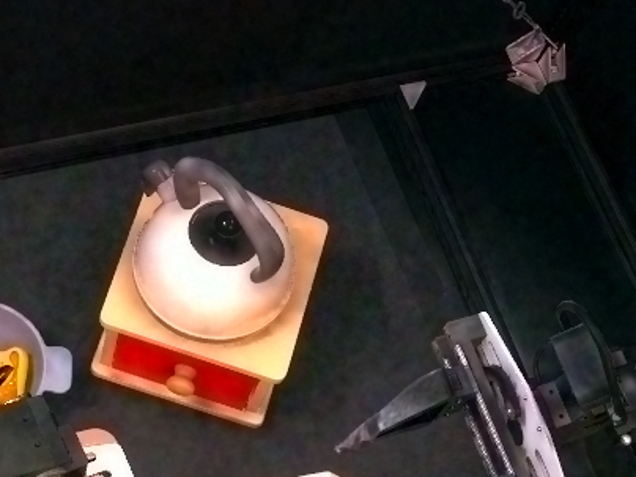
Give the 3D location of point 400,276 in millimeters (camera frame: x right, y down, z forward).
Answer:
(75, 35, 1234)

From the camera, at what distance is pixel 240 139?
126.4 centimetres

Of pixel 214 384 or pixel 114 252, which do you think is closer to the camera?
pixel 214 384

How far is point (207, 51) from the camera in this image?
117.3 centimetres

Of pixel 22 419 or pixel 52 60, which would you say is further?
pixel 52 60

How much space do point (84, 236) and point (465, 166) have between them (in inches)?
14.84

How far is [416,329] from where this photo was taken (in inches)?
47.66

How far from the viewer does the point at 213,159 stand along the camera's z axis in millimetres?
1247

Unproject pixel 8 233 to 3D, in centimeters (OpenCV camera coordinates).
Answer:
(-26.7, -0.4, 116.3)

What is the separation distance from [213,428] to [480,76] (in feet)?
1.513

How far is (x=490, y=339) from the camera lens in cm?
84.1

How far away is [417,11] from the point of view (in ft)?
4.075

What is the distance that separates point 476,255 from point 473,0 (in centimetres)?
23.5

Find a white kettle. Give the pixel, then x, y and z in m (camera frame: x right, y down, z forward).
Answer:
[266, 277], at (-0.037, 0.029, 0.984)

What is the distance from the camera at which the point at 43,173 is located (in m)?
1.199

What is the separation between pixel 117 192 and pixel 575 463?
463 mm

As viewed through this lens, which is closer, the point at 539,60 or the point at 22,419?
the point at 22,419

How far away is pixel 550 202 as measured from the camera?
1.314 m
